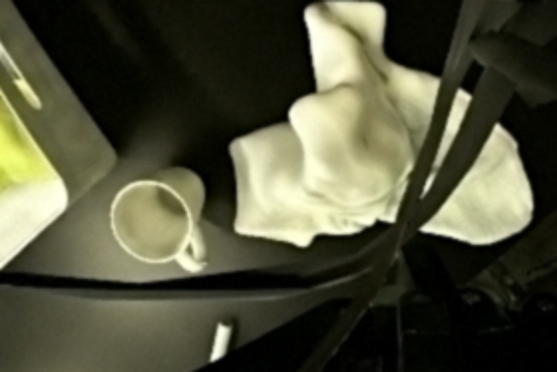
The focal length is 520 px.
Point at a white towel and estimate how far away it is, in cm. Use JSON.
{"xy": [376, 124], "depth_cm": 48.9}
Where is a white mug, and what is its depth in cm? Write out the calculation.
Position in the image: (154, 225)
Endpoints: (156, 173), (161, 262)
Apparent size = √((161 − 156)² + (262 − 173)²) = 89 px
Physical size ≈ 8.6 cm
Distance = focal length × physical size ÷ apparent size = 520 × 8.6 ÷ 89 = 50.2 cm
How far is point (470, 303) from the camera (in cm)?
12.0
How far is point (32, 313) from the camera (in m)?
0.630
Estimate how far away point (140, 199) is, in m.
0.534
